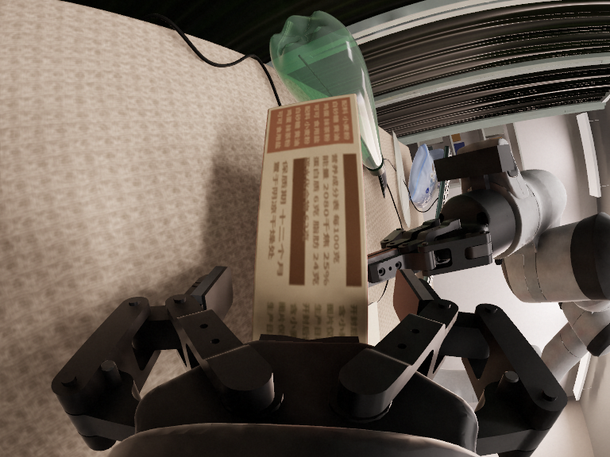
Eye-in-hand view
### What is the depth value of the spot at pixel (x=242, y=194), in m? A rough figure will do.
Maybe 0.21 meters.

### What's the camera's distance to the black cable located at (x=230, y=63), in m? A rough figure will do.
Close to 0.21 meters.

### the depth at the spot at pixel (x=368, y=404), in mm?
Depth: 52 millimeters.

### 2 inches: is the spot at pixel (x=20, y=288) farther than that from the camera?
yes

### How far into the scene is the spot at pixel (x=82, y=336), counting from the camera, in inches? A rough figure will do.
The spot at pixel (x=82, y=336) sits about 4 inches away.

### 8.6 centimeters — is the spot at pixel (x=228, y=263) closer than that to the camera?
no

